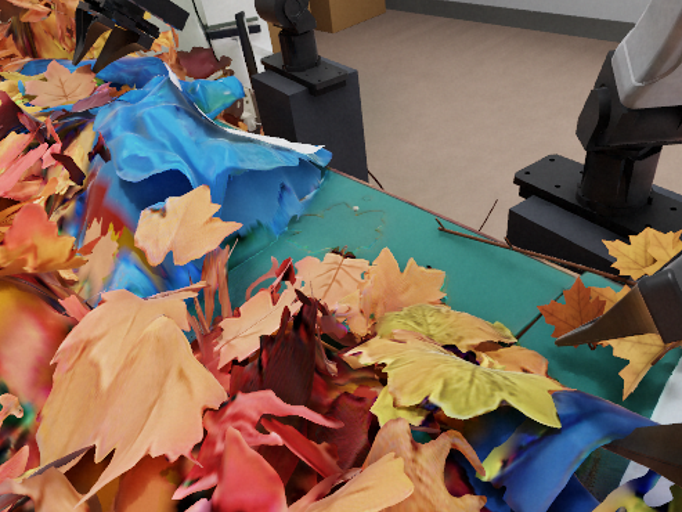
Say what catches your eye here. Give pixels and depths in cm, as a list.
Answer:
- blue plastic bag [523, 469]: 26.5 cm
- yellow leaf [454, 324]: 41.1 cm
- peach leaf [69, 86]: 78.4 cm
- large yellow-green leaf [437, 377]: 30.7 cm

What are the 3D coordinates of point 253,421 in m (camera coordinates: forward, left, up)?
(0.286, 0.046, -0.087)

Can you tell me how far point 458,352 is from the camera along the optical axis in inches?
14.71

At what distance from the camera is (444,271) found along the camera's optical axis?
19.74 inches

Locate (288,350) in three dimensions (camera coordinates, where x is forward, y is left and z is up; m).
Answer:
(0.326, 0.031, -0.057)

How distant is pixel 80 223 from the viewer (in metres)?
0.541

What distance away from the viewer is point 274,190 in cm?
58.7

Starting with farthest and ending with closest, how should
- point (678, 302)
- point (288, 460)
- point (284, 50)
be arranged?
point (284, 50), point (288, 460), point (678, 302)

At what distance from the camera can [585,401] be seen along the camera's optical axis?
287 millimetres

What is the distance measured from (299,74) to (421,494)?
80.4cm

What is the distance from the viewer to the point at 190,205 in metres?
0.445

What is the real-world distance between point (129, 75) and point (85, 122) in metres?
0.289

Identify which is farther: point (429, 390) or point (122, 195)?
point (122, 195)

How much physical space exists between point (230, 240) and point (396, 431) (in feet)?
1.041

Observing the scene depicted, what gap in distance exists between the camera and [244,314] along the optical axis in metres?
0.412

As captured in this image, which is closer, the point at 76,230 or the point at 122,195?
the point at 122,195

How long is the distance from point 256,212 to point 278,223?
35 mm

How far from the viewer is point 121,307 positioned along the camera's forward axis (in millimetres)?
393
